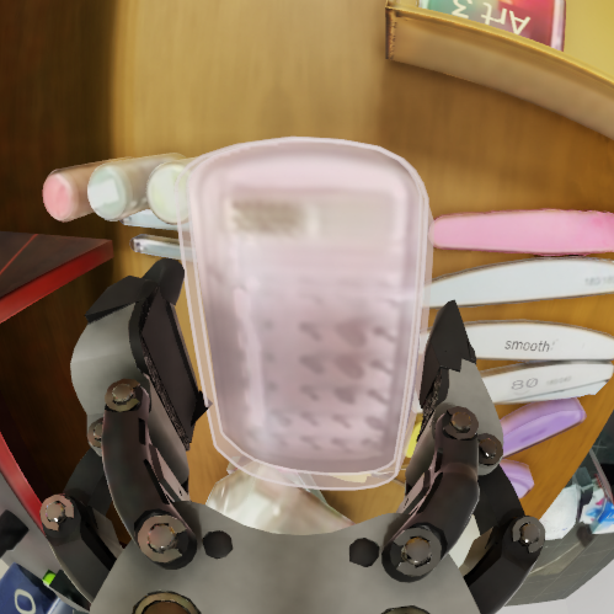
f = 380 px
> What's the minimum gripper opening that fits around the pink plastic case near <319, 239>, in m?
0.068 metres
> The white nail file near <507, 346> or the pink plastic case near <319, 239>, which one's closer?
the pink plastic case
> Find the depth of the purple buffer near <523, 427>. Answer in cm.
24.9 centimetres
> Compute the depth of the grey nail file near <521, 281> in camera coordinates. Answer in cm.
22.6 centimetres
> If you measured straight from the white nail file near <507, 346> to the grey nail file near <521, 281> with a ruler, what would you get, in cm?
5.2 centimetres
